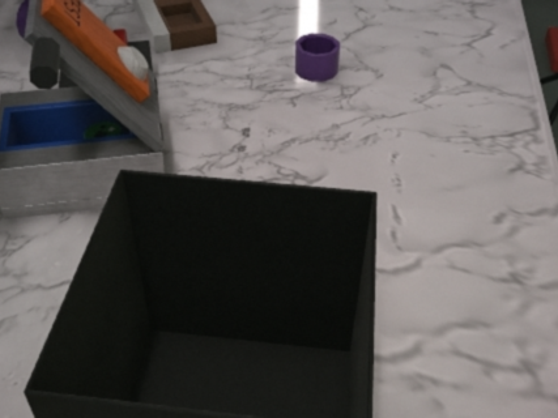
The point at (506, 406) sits 0.45 m from the camera.
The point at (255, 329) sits 0.47 m from the camera.
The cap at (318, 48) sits 0.73 m from the camera.
